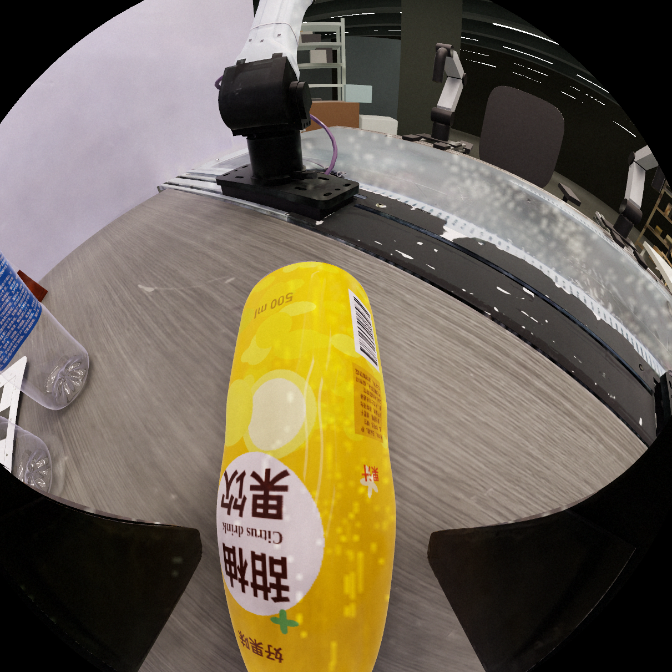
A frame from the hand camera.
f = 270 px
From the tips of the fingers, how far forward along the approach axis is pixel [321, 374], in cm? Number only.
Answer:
1.1
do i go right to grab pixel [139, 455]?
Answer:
nope
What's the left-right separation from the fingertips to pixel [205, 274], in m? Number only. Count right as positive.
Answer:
-0.097
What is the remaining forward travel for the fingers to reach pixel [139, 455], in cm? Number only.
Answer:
5.1
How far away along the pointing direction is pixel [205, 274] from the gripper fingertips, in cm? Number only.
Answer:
14.9
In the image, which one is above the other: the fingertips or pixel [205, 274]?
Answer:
pixel [205, 274]
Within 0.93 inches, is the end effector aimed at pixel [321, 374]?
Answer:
nope
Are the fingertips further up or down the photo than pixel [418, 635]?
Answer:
up
